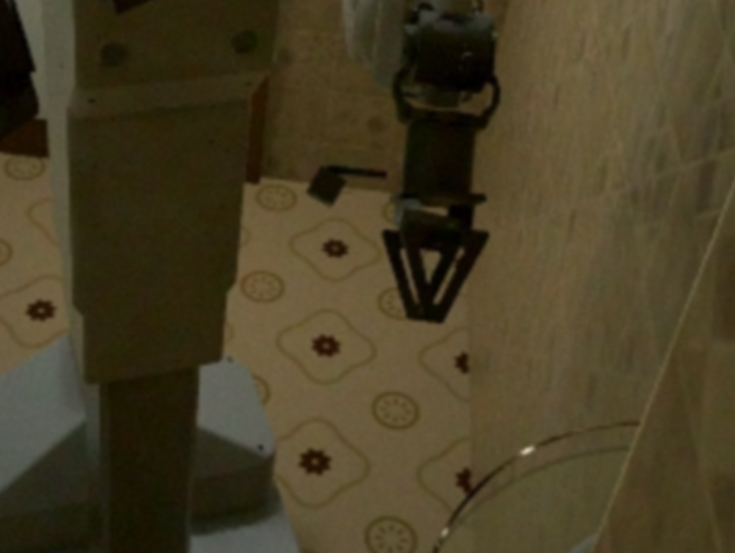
The surface at (59, 117) from the glass corner shelf at (507, 529), distance? In metres, please. Round it.
About 0.6 m

From where the camera stands, is the glass corner shelf at (507, 529) or the surface at (59, 117) closer?
The glass corner shelf at (507, 529)

If I'm looking through this camera, how far away is the surface at (705, 9)? In metres, please. Round it.
About 1.3 m

Where along the depth axis is the surface at (158, 452), counting from the camera? In metres, please. Round it.
About 1.6 m

